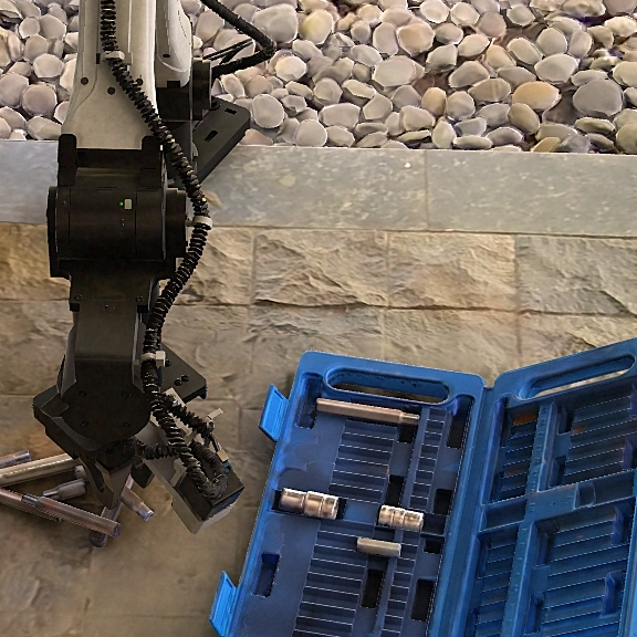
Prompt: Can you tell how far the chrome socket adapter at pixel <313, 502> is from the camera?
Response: 178 cm or so.

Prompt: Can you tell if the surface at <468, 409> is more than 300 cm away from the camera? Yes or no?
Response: no

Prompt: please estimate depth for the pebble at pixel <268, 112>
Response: About 227 cm from the camera.

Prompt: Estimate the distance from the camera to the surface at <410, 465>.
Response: Estimated at 182 cm.

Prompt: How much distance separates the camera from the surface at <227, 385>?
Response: 190 cm or so.

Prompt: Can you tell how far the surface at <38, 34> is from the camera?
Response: It's 235 cm away.

